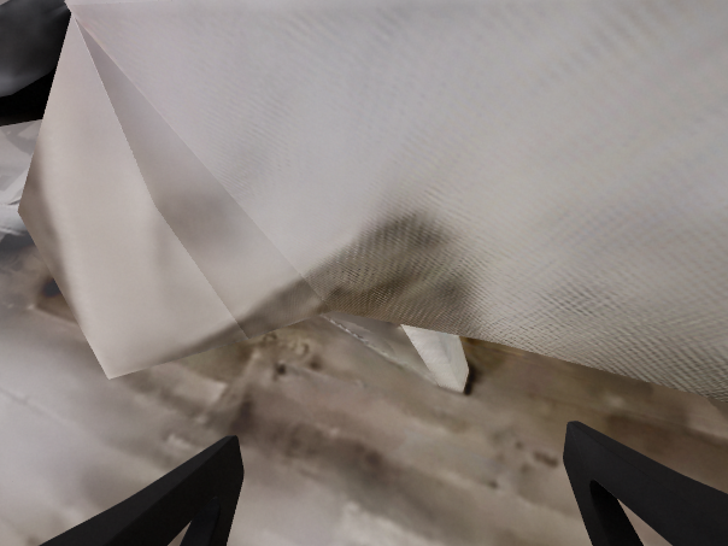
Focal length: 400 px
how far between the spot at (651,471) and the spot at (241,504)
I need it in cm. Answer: 89.7 cm.
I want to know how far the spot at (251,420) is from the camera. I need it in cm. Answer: 89.0 cm.
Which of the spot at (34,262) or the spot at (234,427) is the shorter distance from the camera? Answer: The spot at (234,427).
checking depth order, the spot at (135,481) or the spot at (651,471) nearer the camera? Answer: The spot at (651,471).
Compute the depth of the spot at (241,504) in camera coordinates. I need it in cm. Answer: 81.4 cm.
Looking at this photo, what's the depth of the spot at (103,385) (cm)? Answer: 105.7 cm.
